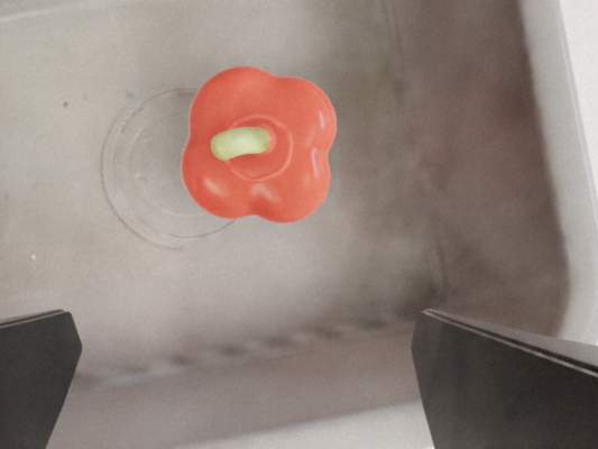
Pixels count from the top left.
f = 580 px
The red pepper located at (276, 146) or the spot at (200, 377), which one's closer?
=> red pepper located at (276, 146)
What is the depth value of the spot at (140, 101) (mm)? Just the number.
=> 221
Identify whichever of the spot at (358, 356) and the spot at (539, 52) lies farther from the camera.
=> spot at (358, 356)
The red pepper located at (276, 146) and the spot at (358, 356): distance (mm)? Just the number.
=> 82
